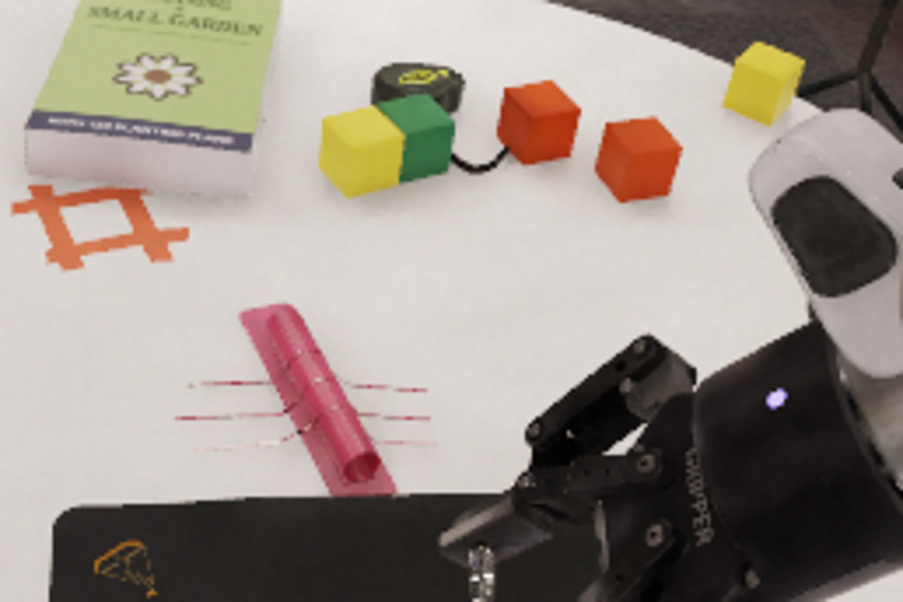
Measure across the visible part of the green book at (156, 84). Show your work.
Real size: about 18.2 cm
Opposite edges: (49, 72), (269, 98)
Apparent size = sqrt((269 - 49)^2 + (98 - 72)^2) = 222 px
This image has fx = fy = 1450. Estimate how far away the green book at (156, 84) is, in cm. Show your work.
Distance = focal length * real size / apparent size = 1450 * 18.2 / 222 = 118.9 cm
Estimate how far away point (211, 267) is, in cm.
109.4
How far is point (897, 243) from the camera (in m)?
0.361
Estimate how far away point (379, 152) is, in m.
1.160
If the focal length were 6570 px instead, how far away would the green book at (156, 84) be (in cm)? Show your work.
Distance = focal length * real size / apparent size = 6570 * 18.2 / 222 = 538.6 cm
